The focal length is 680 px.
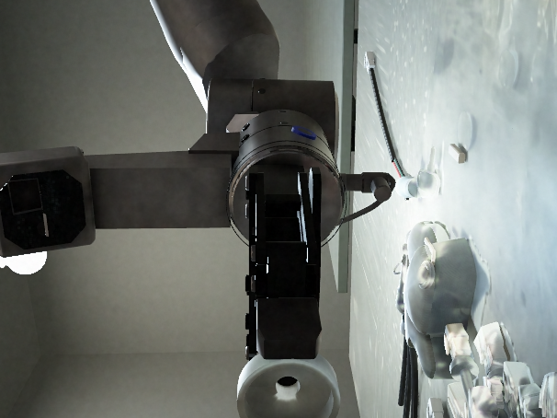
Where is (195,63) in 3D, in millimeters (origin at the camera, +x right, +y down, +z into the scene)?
(-54, -94, 442)

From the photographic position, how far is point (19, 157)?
1.034 ft

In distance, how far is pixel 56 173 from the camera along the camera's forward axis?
1.031ft

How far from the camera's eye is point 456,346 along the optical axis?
542mm

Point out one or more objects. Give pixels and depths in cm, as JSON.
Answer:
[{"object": "round cap", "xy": [286, 405], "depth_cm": 19.8}]

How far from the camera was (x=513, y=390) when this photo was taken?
451mm

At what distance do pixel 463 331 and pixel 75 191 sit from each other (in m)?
0.36

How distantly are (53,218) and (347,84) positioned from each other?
4.620ft

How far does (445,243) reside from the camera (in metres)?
0.59

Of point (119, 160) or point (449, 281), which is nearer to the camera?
point (119, 160)

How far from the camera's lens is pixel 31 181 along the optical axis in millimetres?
336

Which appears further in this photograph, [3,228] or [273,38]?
[273,38]

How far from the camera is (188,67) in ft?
1.48

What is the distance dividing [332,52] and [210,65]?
5.019 feet

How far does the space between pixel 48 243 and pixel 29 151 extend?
45mm

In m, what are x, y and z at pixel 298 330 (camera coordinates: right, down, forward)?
(0.005, 0.033, 0.184)

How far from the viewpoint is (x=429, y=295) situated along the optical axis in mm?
575

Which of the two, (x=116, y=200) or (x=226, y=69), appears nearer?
(x=116, y=200)
